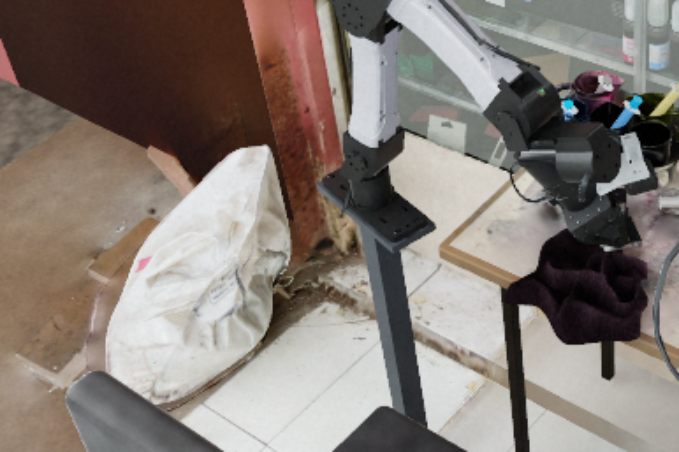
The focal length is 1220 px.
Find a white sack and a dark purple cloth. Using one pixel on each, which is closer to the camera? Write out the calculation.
White sack: pixel (217, 308), depth ~ 244.2 cm
Dark purple cloth: pixel (563, 282), depth ~ 167.9 cm
Comparison: 167.9 < 244.2
Closer: dark purple cloth
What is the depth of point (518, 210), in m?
1.831
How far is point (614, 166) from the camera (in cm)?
149.3
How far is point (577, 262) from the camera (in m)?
1.723
